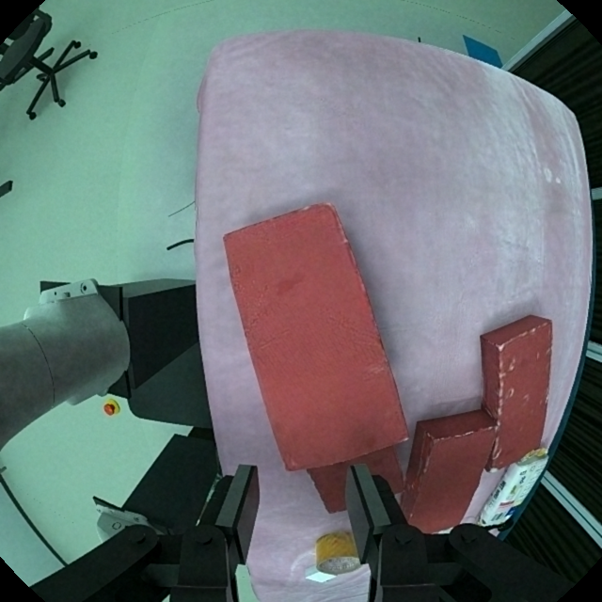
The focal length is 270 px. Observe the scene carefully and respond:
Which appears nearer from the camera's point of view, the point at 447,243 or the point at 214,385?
the point at 447,243

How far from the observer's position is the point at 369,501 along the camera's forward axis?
0.069m

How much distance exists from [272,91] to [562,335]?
60.6 cm

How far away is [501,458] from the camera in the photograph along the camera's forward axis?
0.968 ft

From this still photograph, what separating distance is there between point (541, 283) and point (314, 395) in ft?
1.293

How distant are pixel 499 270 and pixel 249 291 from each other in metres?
0.335

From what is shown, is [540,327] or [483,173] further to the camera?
[483,173]

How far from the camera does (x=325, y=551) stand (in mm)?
336

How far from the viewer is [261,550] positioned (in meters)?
0.390

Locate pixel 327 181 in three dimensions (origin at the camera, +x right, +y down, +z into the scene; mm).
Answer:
(32, -142, 301)

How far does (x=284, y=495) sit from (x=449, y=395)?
300 millimetres

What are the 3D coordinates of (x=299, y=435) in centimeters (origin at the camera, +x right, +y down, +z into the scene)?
(-0.1, 11.8, 21.8)

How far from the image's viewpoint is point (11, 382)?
5.41 inches

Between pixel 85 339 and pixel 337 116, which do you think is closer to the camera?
pixel 85 339

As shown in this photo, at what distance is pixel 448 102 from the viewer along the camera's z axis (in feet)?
0.917

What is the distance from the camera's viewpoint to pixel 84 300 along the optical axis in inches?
11.10

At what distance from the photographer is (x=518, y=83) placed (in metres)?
0.263

